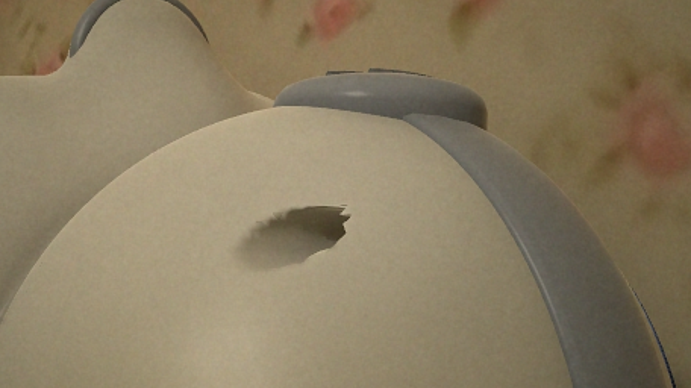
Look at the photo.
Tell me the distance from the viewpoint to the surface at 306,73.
192 mm
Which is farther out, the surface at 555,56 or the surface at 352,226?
the surface at 555,56
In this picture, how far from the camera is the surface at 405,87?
106 mm
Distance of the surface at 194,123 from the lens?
144 mm
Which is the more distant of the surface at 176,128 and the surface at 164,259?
the surface at 176,128
